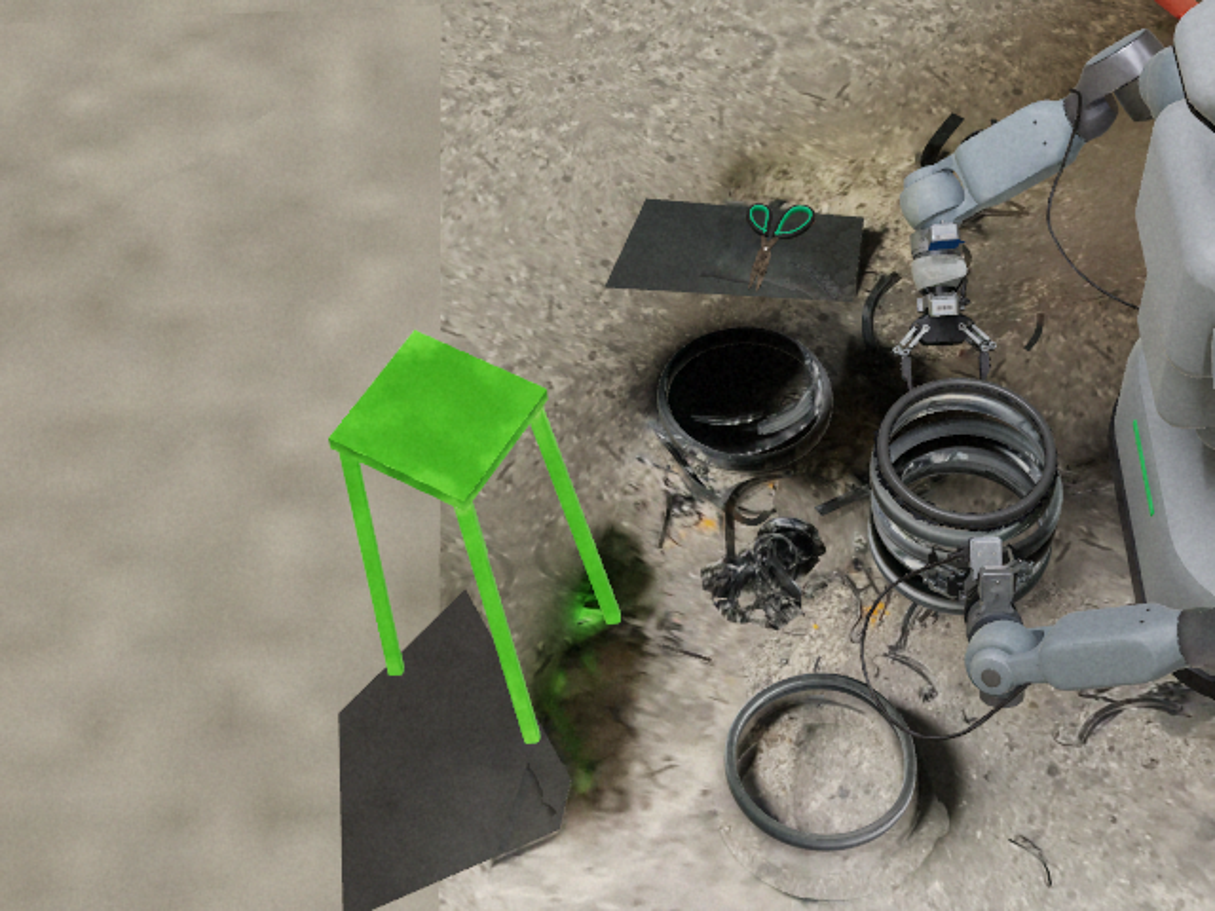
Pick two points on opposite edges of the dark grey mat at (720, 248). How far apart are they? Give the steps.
Actual size ≈ 36.7 cm
Edges: (626, 242), (857, 257)
Size in pixels = √((857 − 626)² + (257 − 242)²) = 231 px
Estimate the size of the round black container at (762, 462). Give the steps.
Actual size ≈ 26.5 cm
Edges: (656, 399), (833, 399)
Size in pixels = 833 − 656 = 177 px
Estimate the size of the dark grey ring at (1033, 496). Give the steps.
Actual size ≈ 25.5 cm
Edges: (873, 455), (1057, 455)
Size in pixels = 1057 − 873 = 184 px
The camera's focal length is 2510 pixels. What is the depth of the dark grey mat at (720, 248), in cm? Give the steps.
Depth = focal length × actual size / size in pixels = 2510 × 36.7 / 231 = 398.8 cm
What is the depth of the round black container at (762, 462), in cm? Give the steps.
Depth = focal length × actual size / size in pixels = 2510 × 26.5 / 177 = 375.8 cm
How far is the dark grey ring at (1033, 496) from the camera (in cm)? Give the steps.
Depth = focal length × actual size / size in pixels = 2510 × 25.5 / 184 = 347.9 cm
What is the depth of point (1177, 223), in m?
2.97
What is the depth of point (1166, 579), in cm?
335.0
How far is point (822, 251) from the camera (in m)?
3.98
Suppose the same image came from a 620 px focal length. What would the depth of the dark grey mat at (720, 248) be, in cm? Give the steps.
Depth = focal length × actual size / size in pixels = 620 × 36.7 / 231 = 98.5 cm
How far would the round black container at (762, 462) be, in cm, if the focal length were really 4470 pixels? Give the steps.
Depth = focal length × actual size / size in pixels = 4470 × 26.5 / 177 = 669.2 cm
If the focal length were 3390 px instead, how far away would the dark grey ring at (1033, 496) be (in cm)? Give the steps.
Depth = focal length × actual size / size in pixels = 3390 × 25.5 / 184 = 469.8 cm
